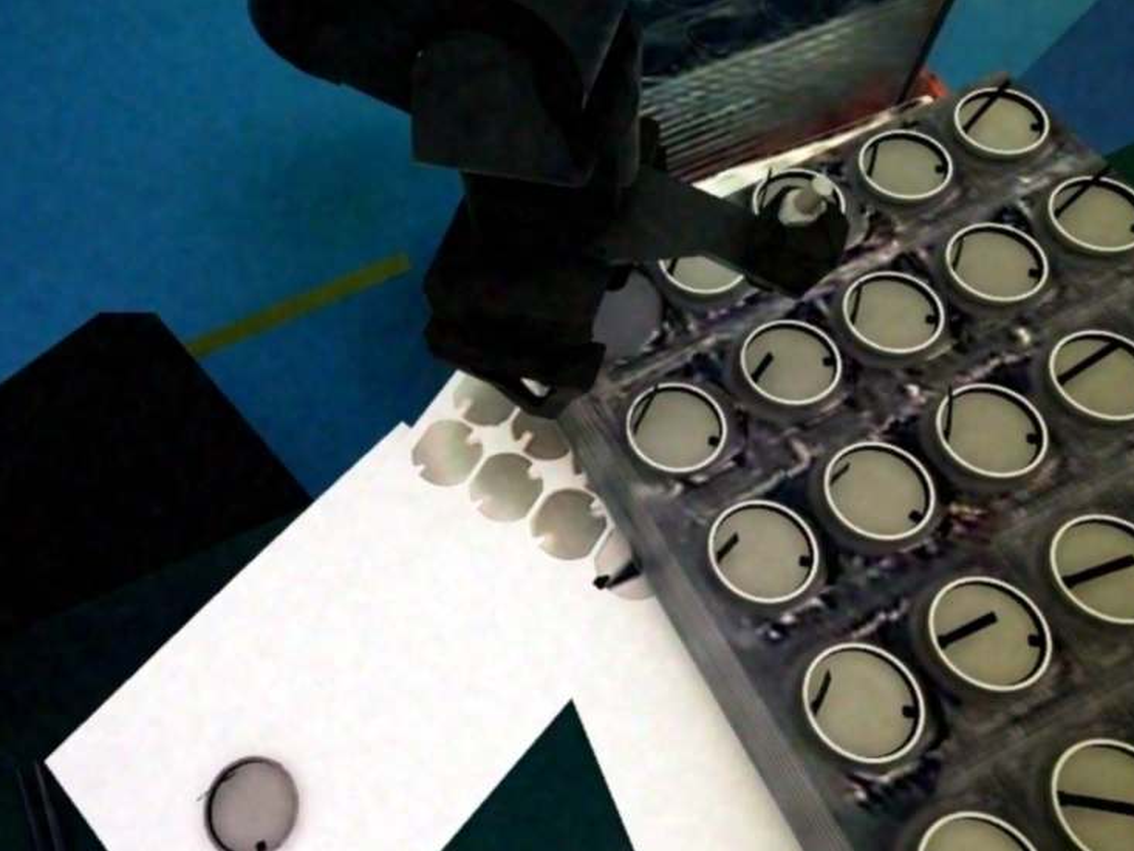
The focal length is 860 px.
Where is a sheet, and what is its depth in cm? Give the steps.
Pixel: (477, 498)
Endpoints: (398, 648), (575, 461)
Size in pixels = √((575 − 398)² + (648 − 461)²) = 257 px
Physical size ≈ 14.5 cm
Distance from the camera = focal length × physical size ÷ size in pixels = 860 × 14.5 ÷ 257 = 48.5 cm
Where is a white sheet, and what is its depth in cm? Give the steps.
Pixel: (678, 760)
Endpoints: (606, 783), (723, 714)
Size in pixels = √((723 − 606)² + (783 − 714)²) = 136 px
Physical size ≈ 6.8 cm
Distance from the camera = focal length × physical size ÷ size in pixels = 860 × 6.8 ÷ 136 = 43.0 cm
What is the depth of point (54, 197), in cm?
172.2
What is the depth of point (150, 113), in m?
1.792
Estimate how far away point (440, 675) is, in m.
0.455
